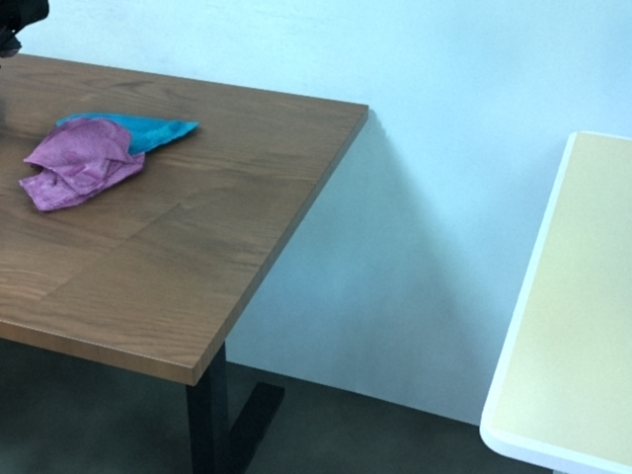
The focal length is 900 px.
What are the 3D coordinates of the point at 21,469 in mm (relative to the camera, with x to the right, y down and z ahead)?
(-627, 495, 1894)

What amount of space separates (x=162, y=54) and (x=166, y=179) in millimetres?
453

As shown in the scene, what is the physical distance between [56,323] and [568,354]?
63.5 centimetres

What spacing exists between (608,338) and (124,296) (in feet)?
2.03

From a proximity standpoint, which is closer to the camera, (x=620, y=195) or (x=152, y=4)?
(x=620, y=195)

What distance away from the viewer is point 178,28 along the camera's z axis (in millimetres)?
1766

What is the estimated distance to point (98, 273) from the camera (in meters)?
1.23

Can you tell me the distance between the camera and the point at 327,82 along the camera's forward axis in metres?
1.72

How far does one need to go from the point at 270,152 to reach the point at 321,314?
1.940 feet

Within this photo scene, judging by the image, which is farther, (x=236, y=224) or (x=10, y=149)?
(x=10, y=149)

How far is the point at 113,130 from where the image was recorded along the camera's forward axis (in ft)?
4.79

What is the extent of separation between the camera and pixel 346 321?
6.616ft

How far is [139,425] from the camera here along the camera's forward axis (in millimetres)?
2012

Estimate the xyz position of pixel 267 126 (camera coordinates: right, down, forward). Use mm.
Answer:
(-89, -200, 1624)

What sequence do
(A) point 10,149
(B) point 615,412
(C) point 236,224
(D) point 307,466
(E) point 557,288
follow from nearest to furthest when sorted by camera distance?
(B) point 615,412 < (E) point 557,288 < (C) point 236,224 < (A) point 10,149 < (D) point 307,466

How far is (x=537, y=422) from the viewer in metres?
0.98

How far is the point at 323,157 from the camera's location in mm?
1529
